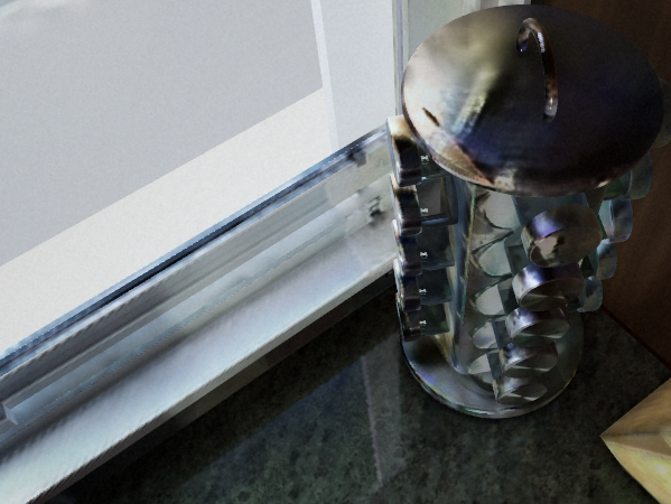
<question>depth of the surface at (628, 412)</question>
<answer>0.652 meters</answer>
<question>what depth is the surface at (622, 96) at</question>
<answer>0.448 meters</answer>
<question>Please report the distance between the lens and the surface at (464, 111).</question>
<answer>0.452 meters</answer>
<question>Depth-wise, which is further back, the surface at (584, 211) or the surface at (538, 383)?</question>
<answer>the surface at (538, 383)</answer>
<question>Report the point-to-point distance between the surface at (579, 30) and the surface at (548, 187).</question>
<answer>0.134 meters</answer>
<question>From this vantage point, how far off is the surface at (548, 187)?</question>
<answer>0.418 meters</answer>
